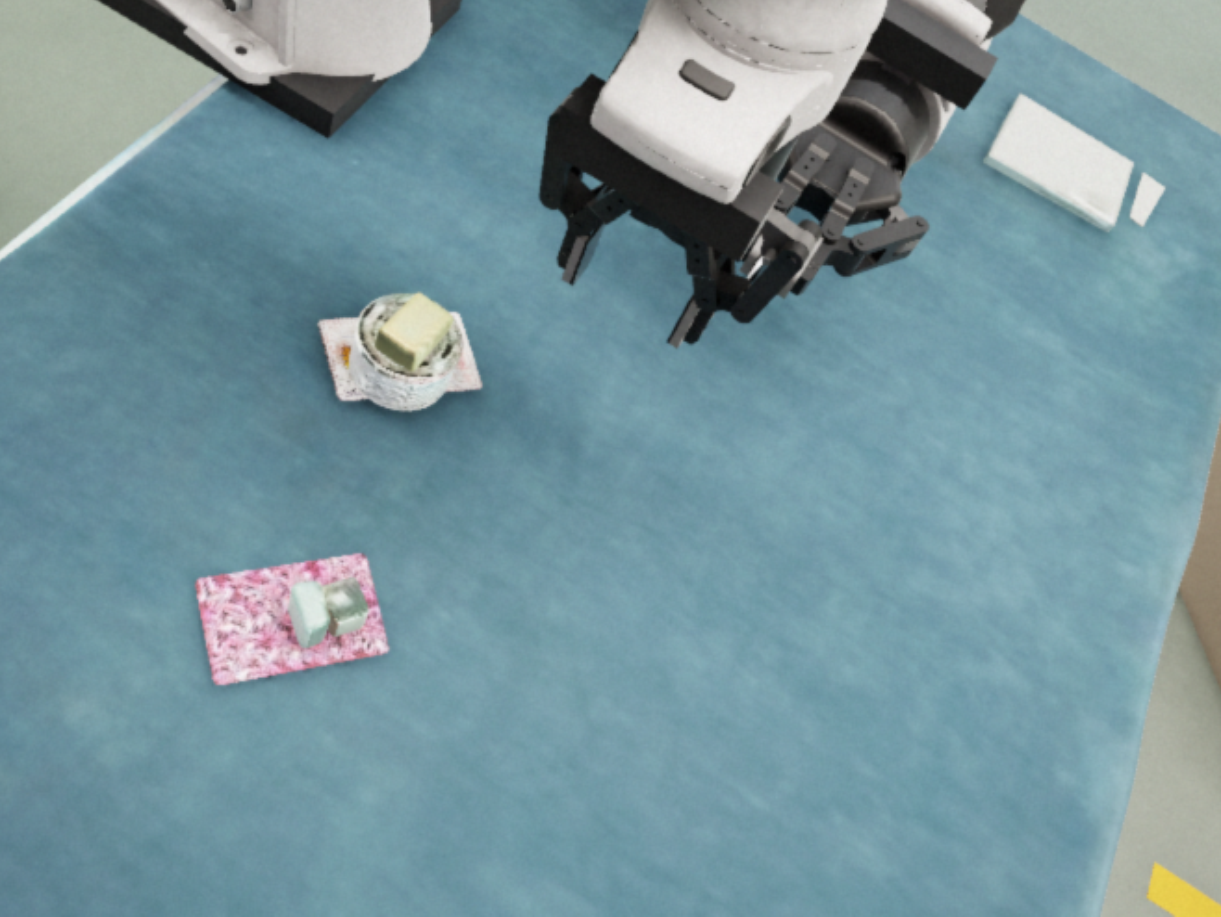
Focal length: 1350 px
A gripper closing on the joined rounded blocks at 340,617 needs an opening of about 36mm.
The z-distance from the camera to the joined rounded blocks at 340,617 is 655mm.
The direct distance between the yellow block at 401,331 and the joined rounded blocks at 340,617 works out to 158mm.
